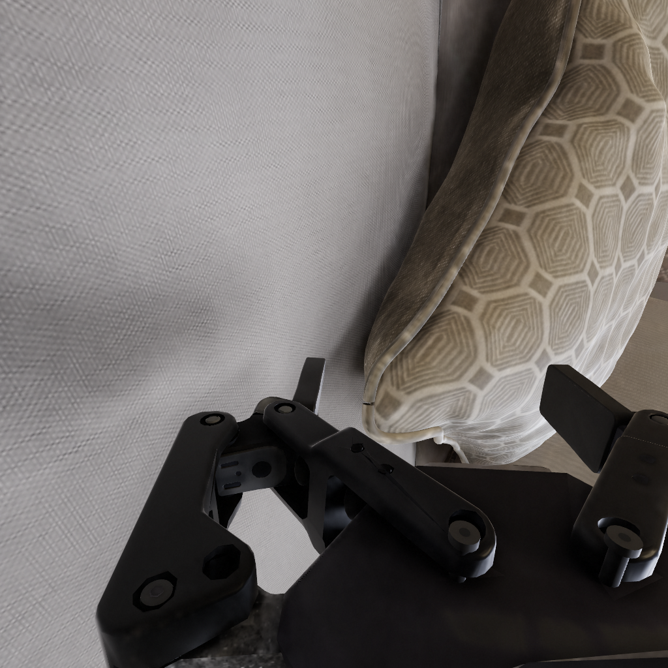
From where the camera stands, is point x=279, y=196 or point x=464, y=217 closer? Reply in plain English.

Pretty sure it's point x=279, y=196.

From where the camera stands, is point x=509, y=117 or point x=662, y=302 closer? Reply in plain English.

Pretty sure it's point x=509, y=117.

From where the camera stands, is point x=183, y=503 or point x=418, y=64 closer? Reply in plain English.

Pretty sure it's point x=183, y=503.

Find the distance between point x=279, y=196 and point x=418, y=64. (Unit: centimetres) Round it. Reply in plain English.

They're about 16 cm apart.

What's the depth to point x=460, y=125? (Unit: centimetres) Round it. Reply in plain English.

I'd estimate 35 cm.

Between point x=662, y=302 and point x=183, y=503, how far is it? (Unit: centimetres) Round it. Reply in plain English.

It's about 128 cm.

